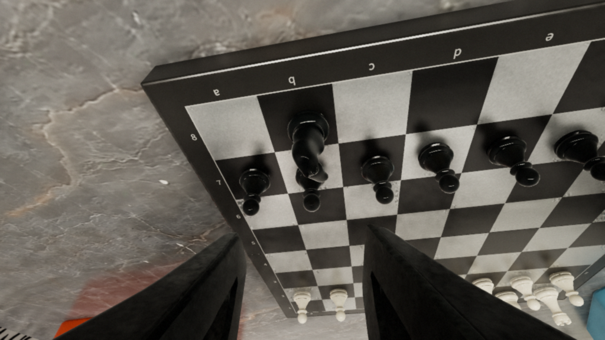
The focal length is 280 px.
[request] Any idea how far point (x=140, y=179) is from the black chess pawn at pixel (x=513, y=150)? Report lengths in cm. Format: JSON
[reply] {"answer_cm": 20.6}
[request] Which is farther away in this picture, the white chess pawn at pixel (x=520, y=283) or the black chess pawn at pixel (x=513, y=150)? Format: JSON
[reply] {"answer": "white chess pawn"}
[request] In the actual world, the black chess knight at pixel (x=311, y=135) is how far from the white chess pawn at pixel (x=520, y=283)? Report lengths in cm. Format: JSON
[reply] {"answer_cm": 24.3}
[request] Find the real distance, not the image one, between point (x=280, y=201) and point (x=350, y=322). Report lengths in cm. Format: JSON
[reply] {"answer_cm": 28.8}
